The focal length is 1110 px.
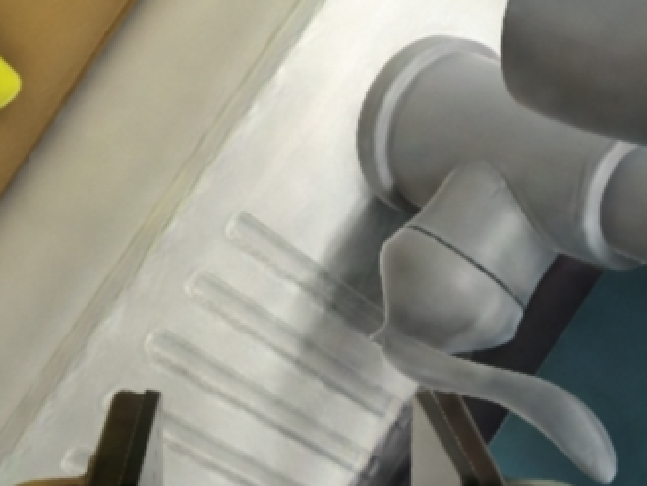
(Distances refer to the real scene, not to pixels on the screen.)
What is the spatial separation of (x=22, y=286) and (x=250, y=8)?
0.104 meters

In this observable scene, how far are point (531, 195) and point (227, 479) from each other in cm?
12.0

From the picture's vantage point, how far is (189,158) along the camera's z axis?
0.286 m

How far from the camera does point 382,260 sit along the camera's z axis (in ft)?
0.890

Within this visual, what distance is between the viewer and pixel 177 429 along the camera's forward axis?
0.981ft

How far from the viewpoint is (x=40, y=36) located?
0.340 m

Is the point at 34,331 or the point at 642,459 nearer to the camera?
the point at 642,459

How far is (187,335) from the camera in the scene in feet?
0.949

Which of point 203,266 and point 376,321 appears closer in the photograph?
point 203,266

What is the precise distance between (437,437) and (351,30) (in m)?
0.157

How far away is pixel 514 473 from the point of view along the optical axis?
281 millimetres

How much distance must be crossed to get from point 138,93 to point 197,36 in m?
0.025

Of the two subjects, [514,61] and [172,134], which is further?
[172,134]

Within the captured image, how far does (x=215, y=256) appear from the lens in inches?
11.28

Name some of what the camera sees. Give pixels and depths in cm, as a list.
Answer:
- faucet handle (453, 292): 25.6 cm

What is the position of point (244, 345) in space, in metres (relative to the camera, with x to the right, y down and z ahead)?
(-0.021, 0.028, 0.300)

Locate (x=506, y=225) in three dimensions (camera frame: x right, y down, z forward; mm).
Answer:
(42, -4, 260)

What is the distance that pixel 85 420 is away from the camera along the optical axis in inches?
11.03
